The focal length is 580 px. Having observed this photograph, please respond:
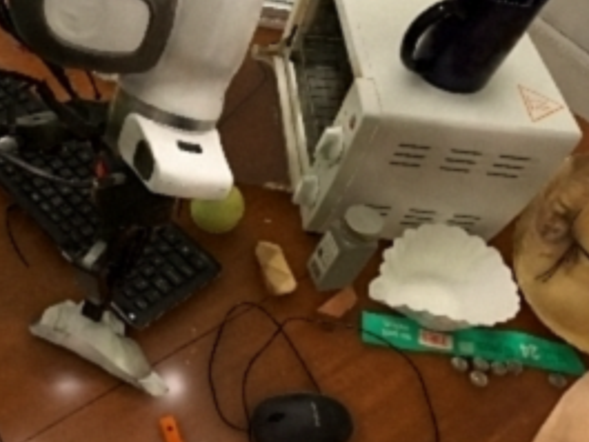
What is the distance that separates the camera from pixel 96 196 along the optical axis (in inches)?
18.60

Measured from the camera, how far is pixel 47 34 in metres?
0.364

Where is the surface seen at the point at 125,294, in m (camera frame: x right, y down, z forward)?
(-0.183, 0.078, 0.597)

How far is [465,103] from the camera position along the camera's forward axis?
670mm

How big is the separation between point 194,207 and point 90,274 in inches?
9.68

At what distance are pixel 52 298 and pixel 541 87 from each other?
56.8 cm

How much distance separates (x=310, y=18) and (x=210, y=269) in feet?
1.407

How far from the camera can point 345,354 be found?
2.202 ft

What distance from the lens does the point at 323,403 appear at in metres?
0.586

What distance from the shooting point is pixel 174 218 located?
0.719 metres

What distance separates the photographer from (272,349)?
0.643 m

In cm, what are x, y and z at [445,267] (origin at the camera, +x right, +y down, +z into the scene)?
(16.8, 6.1, 77.7)

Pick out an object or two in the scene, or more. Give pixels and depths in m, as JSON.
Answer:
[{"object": "green packet", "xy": [501, 343], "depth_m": 0.737}, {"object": "white crumpled cloth", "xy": [112, 347], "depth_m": 0.538}, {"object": "white fluted paper filter", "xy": [483, 289], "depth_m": 0.768}]

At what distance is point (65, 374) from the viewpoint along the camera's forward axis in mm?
542
